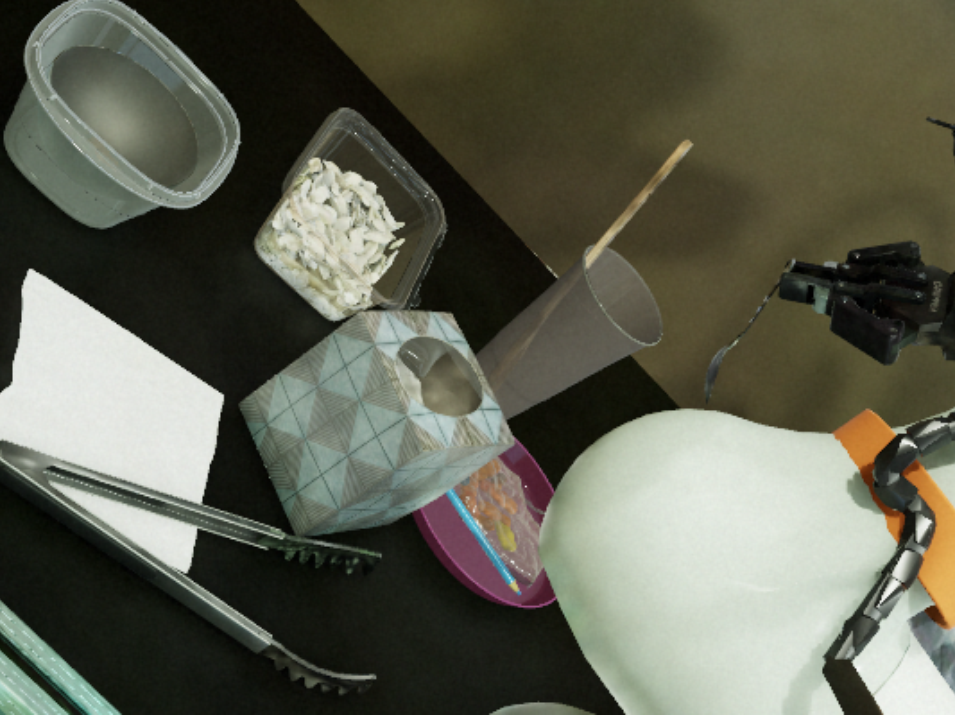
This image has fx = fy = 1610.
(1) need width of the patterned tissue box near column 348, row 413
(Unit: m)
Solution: roughly 0.17 m
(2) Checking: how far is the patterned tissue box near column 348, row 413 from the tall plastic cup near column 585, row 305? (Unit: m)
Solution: roughly 0.27 m
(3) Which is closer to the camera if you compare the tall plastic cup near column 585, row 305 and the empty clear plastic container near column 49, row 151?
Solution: the empty clear plastic container
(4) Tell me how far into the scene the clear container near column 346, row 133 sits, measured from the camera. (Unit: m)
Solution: roughly 1.38 m
